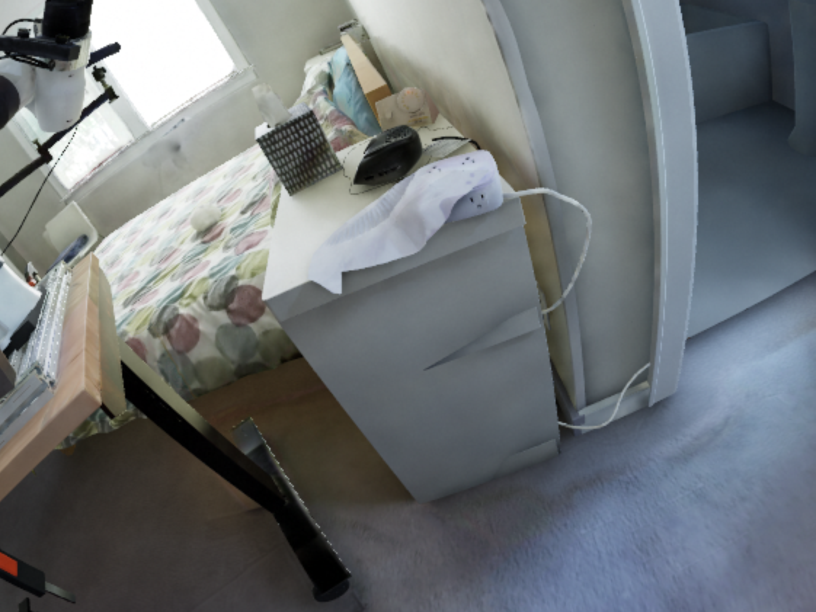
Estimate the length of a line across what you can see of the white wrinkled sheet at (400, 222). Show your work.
Physical size ≈ 22.8 cm
Edges: (319, 283), (470, 170)
Size in the image = √((470 − 319)² + (283 − 170)²) = 189 px
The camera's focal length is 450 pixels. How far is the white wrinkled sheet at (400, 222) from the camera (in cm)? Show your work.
Distance = focal length × physical size / size in the image = 450 × 22.8 / 189 = 54.3 cm
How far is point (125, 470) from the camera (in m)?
1.597
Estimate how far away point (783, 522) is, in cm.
53.7
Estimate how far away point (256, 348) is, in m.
1.261
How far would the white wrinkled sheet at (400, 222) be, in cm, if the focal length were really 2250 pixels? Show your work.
Distance = focal length × physical size / size in the image = 2250 × 22.8 / 189 = 271.4 cm
